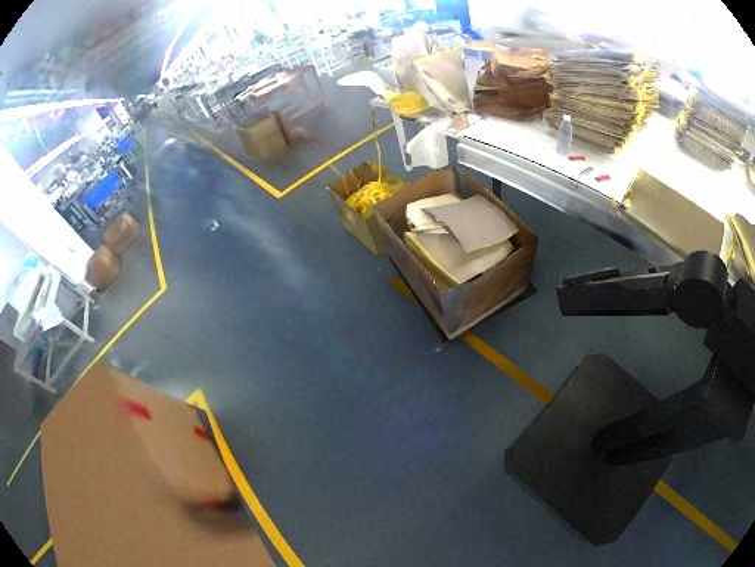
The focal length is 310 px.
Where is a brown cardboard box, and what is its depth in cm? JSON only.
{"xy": [457, 319], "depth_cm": 129.3}
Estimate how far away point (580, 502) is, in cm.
71.6
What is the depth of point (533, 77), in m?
1.110
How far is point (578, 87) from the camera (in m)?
0.915
